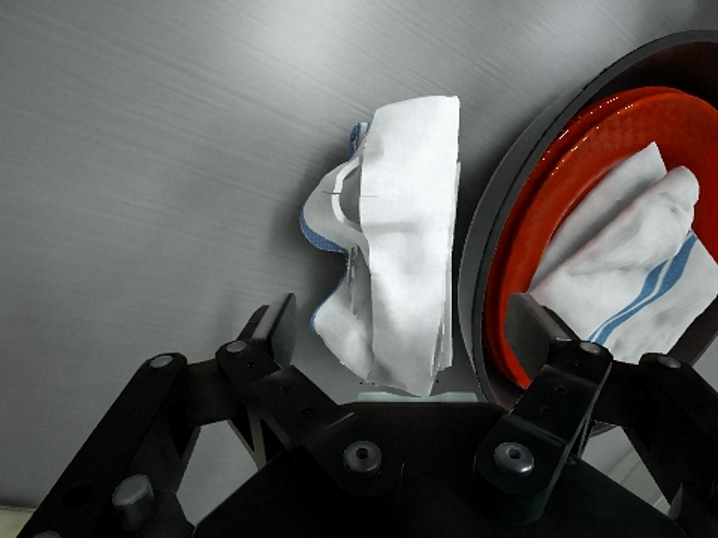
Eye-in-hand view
Range to the white towel at x=410, y=326? Round it.
The white towel at x=410, y=326 is at a depth of 7 inches.
What depth does the camera see pixel x=9, y=272 at? Round it.
The camera sees pixel x=9, y=272 at a depth of 7 inches.
I need to know: is pixel x=385, y=41 nearer the camera than pixel x=699, y=75 is?
yes
